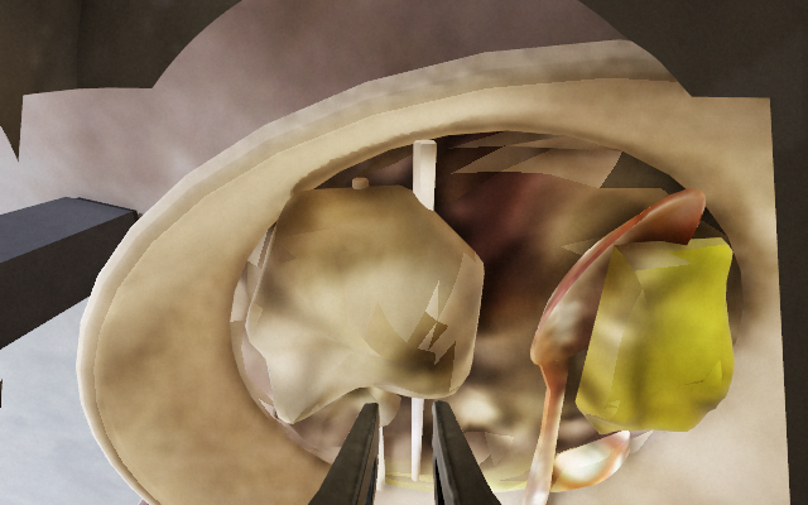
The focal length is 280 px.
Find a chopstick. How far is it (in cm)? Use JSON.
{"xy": [424, 192], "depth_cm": 7.2}
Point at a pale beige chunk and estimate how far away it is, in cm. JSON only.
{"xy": [349, 322], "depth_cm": 5.7}
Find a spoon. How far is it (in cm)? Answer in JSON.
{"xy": [563, 306], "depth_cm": 8.8}
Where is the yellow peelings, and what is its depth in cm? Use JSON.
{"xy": [652, 380], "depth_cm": 8.6}
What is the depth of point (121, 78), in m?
0.012
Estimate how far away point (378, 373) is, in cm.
7.2
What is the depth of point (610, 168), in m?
0.071
